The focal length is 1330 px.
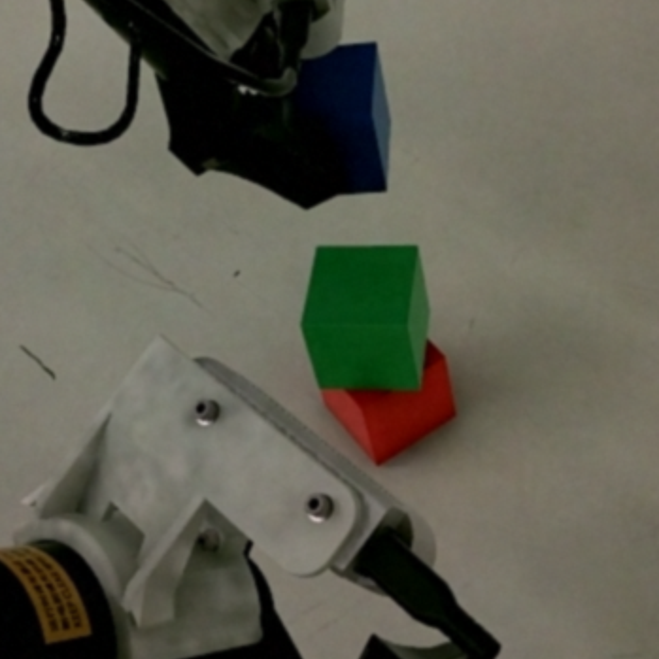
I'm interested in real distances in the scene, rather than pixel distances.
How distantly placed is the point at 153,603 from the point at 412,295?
293 mm

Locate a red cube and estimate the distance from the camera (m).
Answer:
[365, 418], 0.645 m

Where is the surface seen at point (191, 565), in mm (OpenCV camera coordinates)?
(-39, 66, 377)

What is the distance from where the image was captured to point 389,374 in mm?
634

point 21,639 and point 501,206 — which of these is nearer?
point 21,639

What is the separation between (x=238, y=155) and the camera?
596 millimetres

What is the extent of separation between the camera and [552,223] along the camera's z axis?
29.98 inches

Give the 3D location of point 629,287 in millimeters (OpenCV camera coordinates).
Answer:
(162, -22, 722)

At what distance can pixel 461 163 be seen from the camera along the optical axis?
0.81 meters

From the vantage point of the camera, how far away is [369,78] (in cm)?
60.0

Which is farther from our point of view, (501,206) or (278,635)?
(501,206)

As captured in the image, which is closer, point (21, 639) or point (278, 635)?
point (21, 639)

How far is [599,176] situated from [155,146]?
0.29 metres

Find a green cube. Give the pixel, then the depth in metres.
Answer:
(372, 306), 0.613 metres

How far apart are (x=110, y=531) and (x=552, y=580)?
30.4cm

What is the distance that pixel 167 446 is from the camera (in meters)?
0.36

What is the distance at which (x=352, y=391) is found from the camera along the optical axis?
64.7 cm

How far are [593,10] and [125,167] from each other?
1.067ft

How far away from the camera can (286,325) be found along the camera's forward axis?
29.46 inches
